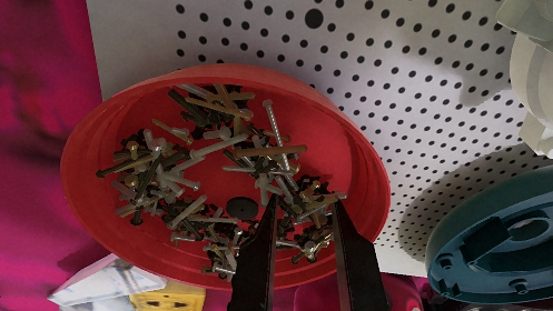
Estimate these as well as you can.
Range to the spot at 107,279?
Approximately 19.3 cm

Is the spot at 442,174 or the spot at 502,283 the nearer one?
The spot at 442,174

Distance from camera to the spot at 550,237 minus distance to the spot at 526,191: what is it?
Approximately 5.1 cm

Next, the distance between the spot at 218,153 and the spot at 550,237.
Approximately 20.5 cm

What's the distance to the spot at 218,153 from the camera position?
Approximately 13.2 cm

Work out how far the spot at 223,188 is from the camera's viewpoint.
Approximately 14.7 cm

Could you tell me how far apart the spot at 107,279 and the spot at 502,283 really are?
Approximately 26.2 cm

